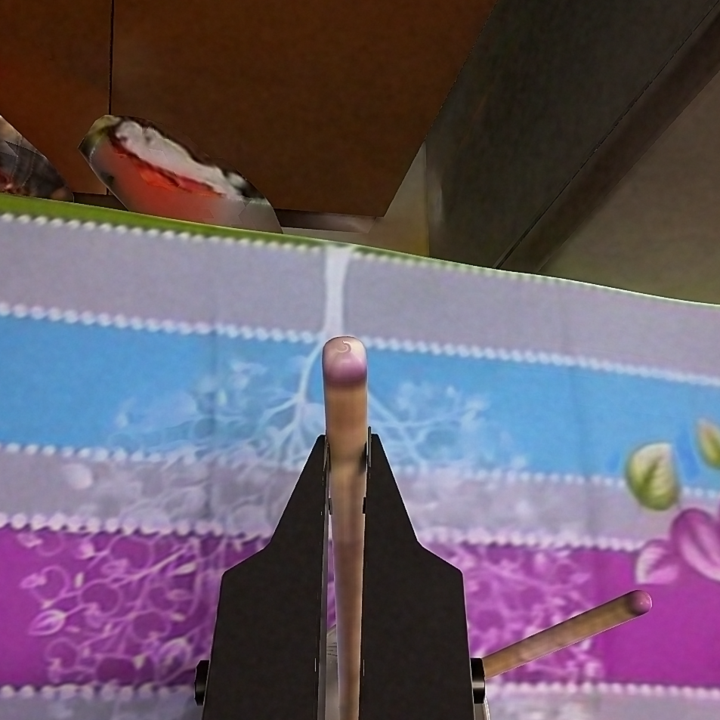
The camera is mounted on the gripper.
Can you tell how far the wooden chopstick at pixel x=525, y=650 is from the camera? Round it. Say it as you would aloud.
Answer: twenty-nine centimetres
How far off is the point at x=529, y=248 from whoever took this picture? Round it. Say it as you would aloud.
Answer: one hundred four centimetres
What's the camera's distance to the point at x=479, y=95? Round it. Say it as you would aloud.
Answer: one hundred twenty-eight centimetres
Camera distance of the point at x=390, y=0? Round it. Say it as you would aloud.
Answer: ninety-six centimetres
